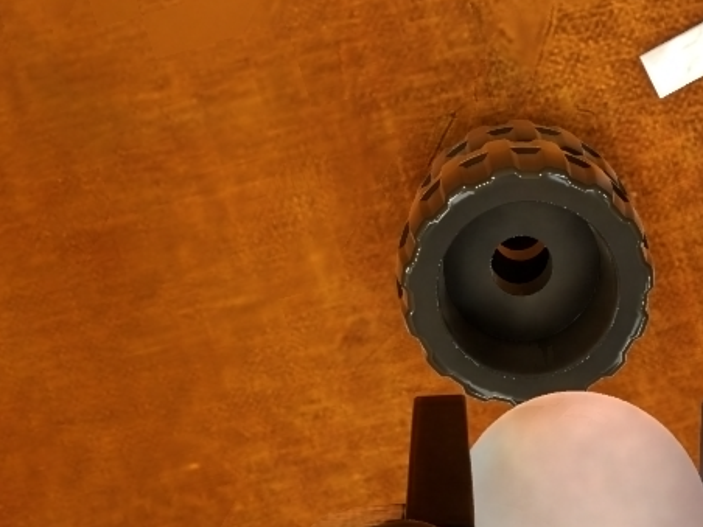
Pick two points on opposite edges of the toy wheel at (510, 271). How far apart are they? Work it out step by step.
Real size ≈ 5.8 cm
Opposite edges: (398, 296), (646, 242)
Size in pixels = √((646 - 398)² + (296 - 242)²) = 254 px
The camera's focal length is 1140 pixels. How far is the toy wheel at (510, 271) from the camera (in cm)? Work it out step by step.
Depth = focal length · real size / size in pixels = 1140 · 5.8 / 254 = 26.0 cm
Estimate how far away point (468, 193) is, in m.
0.256
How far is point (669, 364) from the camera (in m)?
0.330
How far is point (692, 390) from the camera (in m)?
0.331
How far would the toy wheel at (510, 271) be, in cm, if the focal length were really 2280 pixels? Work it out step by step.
Depth = focal length · real size / size in pixels = 2280 · 5.8 / 254 = 52.1 cm
